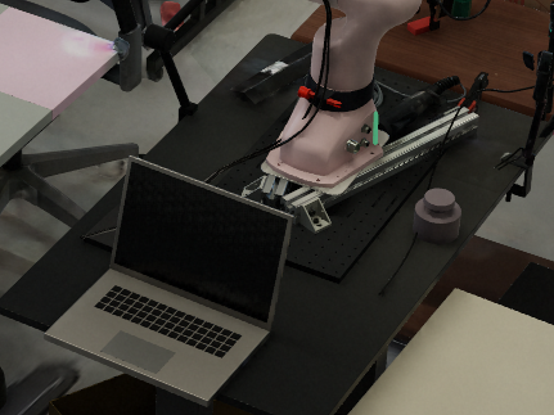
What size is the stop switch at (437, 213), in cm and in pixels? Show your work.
Physical size ~ 9.6 cm
Edge pixels: (434, 244), (440, 189)
Size in pixels = sqrt((440 - 434)**2 + (244 - 189)**2) = 55 px
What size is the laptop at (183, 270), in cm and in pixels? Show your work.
Physical size ~ 34.0 cm
Edge pixels: (138, 378), (218, 187)
Size in pixels = sqrt((218 - 138)**2 + (378 - 187)**2) = 207 px
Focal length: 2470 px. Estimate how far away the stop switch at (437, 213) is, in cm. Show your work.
Distance from the camera = focal length * physical size / size in pixels = 2470 * 9.6 / 55 = 431.1 cm
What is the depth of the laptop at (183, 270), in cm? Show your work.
Distance from the camera = focal length * physical size / size in pixels = 2470 * 34.0 / 207 = 405.7 cm
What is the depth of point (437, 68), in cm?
482.4
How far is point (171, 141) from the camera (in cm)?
451.6
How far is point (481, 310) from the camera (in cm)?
425.6
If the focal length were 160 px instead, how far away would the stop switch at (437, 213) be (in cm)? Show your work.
Distance from the camera = focal length * physical size / size in pixels = 160 * 9.6 / 55 = 27.9 cm
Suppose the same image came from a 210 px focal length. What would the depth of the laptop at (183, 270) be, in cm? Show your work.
Distance from the camera = focal length * physical size / size in pixels = 210 * 34.0 / 207 = 34.5 cm
